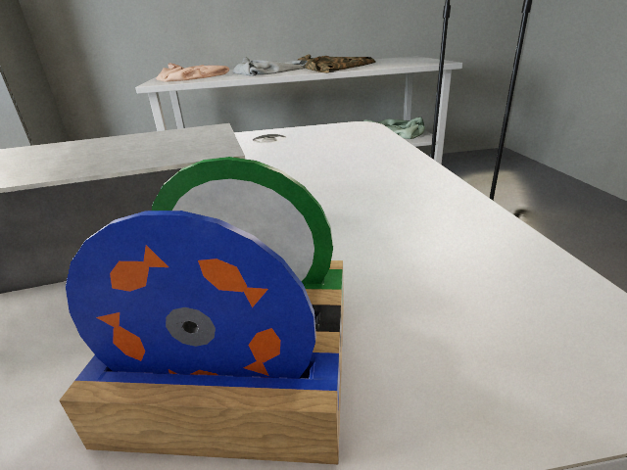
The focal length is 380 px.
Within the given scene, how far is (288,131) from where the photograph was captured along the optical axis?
820mm

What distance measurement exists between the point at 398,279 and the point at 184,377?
0.639 feet

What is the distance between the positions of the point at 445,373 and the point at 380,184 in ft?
1.064

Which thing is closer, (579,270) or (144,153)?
(579,270)

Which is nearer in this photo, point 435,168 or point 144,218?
point 144,218

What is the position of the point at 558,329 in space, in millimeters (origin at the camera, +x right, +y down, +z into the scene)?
(171, 66, 264)

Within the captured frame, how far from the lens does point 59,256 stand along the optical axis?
33.8cm

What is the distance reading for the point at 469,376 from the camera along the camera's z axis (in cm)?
23.4

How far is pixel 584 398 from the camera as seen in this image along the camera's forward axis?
0.216 metres

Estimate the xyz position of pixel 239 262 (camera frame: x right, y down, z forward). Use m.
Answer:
(-0.032, 0.012, 0.161)

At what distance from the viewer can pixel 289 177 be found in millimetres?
220

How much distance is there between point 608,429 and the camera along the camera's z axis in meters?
0.199

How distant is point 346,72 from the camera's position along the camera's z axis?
73.07 inches

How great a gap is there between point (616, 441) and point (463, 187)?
348 millimetres

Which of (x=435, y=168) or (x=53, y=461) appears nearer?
(x=53, y=461)

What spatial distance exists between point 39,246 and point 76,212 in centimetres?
4.5

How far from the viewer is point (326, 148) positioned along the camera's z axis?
2.268ft

